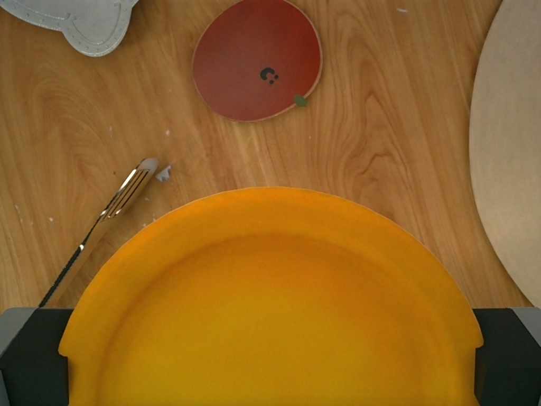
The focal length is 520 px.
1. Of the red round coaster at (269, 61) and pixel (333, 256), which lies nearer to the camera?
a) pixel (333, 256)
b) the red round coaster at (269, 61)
a)
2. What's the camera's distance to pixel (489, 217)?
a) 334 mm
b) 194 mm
a)
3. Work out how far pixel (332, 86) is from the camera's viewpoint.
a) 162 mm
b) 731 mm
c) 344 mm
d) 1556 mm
c)
